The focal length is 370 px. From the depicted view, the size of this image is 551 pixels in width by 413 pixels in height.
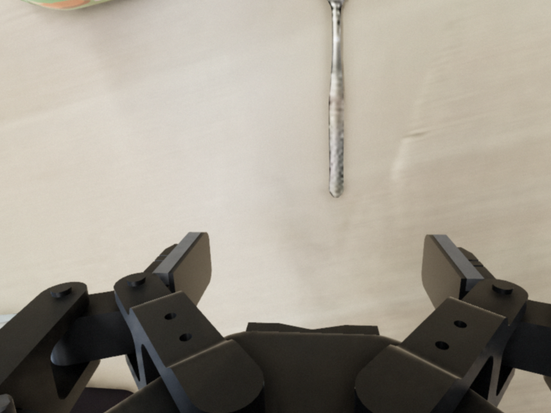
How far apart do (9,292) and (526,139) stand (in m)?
0.379

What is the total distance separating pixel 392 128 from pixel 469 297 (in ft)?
0.490

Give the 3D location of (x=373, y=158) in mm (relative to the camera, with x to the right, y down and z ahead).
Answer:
(62, -31, 230)

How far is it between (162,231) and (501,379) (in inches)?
8.66

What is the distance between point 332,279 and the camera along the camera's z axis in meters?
0.259

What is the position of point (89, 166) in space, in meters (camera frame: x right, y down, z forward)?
(-0.125, -0.028, 0.254)

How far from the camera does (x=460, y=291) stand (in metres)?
0.106

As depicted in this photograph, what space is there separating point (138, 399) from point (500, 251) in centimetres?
24.3

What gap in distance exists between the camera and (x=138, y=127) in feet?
0.795

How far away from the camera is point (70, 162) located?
25.5 centimetres

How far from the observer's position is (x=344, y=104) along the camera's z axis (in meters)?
0.222

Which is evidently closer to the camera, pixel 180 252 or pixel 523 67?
pixel 180 252

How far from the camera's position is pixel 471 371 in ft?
0.214

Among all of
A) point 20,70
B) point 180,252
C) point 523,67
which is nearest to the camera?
point 180,252

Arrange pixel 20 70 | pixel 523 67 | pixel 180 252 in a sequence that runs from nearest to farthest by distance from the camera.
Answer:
pixel 180 252 → pixel 523 67 → pixel 20 70

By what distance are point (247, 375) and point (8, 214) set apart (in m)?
0.282

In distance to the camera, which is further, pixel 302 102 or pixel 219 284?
pixel 219 284

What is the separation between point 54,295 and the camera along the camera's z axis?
0.102m

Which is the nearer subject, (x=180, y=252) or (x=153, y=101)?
(x=180, y=252)

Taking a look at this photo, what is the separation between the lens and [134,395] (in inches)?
2.79

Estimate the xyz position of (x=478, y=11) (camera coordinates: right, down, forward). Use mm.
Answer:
(114, -110, 198)

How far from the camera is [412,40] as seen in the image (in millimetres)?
207

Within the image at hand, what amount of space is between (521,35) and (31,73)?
0.297m
